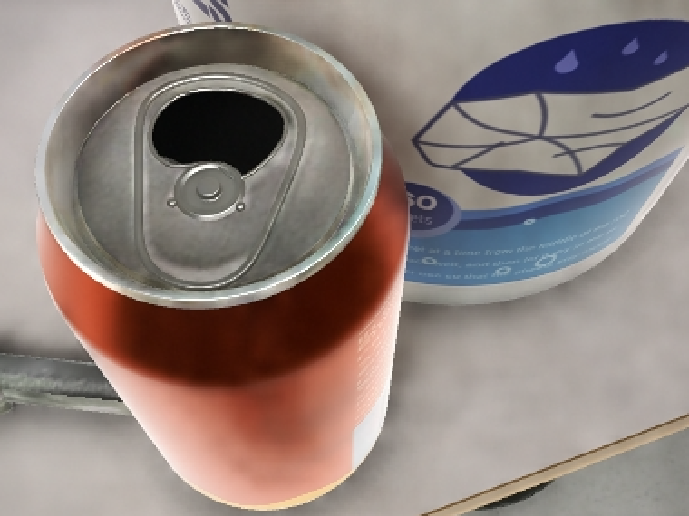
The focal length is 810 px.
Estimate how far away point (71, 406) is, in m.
0.223
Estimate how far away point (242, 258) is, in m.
0.123
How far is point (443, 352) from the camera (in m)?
0.241
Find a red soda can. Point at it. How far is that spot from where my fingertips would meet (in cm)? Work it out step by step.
Where the fingertips would meet: at (340, 454), depth ≈ 8.2 cm
Red soda can: at (245, 201), depth ≈ 12.8 cm
Forward = object depth - fingertip depth = 12.8 - 8.2 = 4.6 cm
Right of the fingertips ≈ -1.6 cm
Down from the fingertips ≈ -2.9 cm
Total distance = √(forward² + right² + down²) = √(4.6² + (-1.6)² + (-2.9)²) = 5.7 cm
